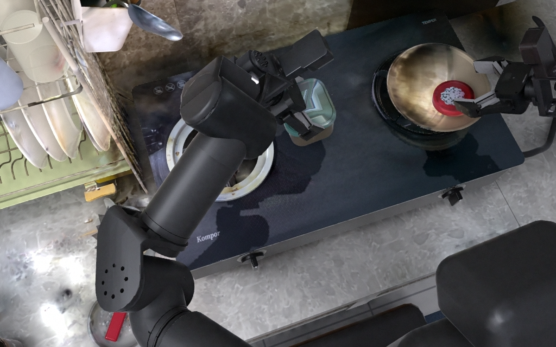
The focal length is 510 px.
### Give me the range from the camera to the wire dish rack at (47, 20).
58.5 cm

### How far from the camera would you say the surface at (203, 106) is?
63.5 cm

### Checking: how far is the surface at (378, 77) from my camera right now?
107.4 cm

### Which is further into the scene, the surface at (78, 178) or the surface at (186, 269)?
The surface at (78, 178)

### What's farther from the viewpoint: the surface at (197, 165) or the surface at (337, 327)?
The surface at (337, 327)

